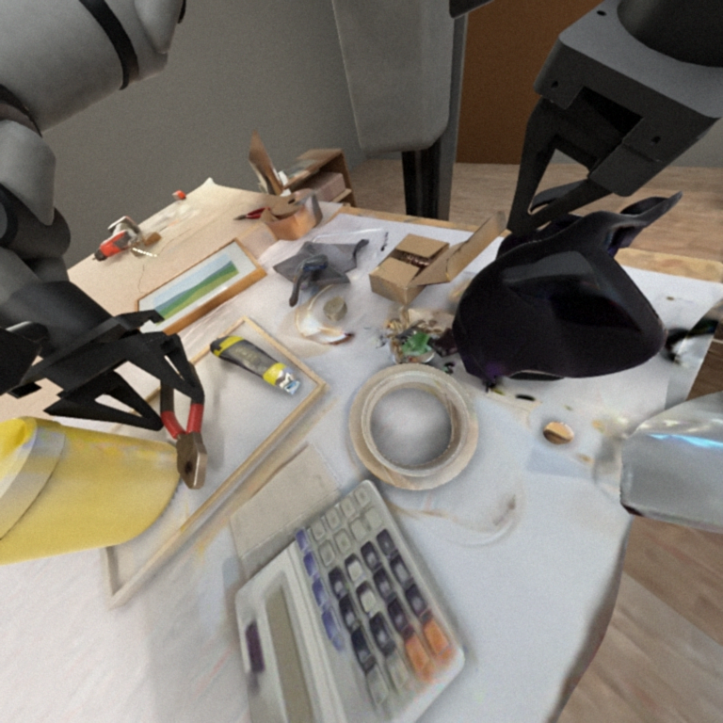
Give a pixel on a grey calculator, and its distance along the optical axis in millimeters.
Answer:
[331, 656], 135 millimeters

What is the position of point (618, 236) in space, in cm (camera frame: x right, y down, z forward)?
(19.6, -9.5, 16.5)

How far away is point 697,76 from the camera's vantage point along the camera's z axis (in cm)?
7.9

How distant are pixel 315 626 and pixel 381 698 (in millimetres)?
49

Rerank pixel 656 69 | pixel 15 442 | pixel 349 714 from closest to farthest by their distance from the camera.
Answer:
pixel 656 69, pixel 349 714, pixel 15 442

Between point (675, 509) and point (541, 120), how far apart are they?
232 millimetres

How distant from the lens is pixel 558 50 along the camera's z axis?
85mm

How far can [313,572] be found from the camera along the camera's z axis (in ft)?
0.514

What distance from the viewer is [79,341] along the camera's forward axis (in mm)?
173

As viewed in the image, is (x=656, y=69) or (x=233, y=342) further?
(x=233, y=342)

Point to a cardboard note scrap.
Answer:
(278, 512)

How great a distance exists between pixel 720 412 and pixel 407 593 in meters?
0.246

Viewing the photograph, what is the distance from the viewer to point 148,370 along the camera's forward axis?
0.650 ft

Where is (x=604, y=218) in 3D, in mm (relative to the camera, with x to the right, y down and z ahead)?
(157, -92, 139)

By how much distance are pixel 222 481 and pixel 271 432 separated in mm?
64

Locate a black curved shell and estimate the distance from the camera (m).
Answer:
[544, 325], 0.161 m

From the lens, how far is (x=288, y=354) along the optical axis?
0.276m

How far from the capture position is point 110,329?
0.181 metres

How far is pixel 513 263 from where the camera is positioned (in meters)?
0.170

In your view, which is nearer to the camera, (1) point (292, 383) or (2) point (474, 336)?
(2) point (474, 336)
